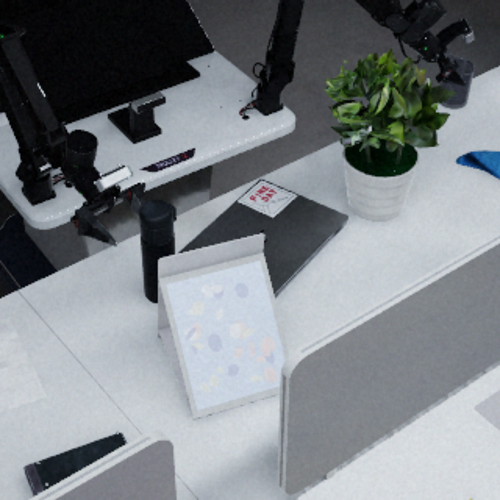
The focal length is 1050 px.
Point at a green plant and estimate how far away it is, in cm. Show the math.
Location: (414, 108)
Edges: (345, 180), (411, 59)
Size in pixels = √((411 − 345)² + (180 − 59)²) = 138 px
Physical size ≈ 28.0 cm
Distance = focal length × physical size ÷ size in pixels = 1050 × 28.0 ÷ 138 = 213.0 cm
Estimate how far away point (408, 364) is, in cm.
169.1
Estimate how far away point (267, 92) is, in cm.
246.3
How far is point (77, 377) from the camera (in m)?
1.895
